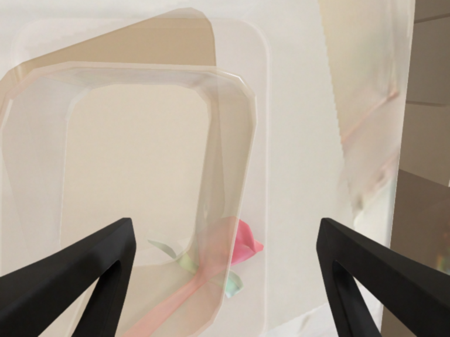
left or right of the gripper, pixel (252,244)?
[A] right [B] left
A
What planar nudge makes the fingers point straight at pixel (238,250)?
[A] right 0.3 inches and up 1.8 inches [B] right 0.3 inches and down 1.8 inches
B
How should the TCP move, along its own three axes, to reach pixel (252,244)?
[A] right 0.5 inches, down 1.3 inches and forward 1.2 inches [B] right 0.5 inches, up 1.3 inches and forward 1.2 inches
A
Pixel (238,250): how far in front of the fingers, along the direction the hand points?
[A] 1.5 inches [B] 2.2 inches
A
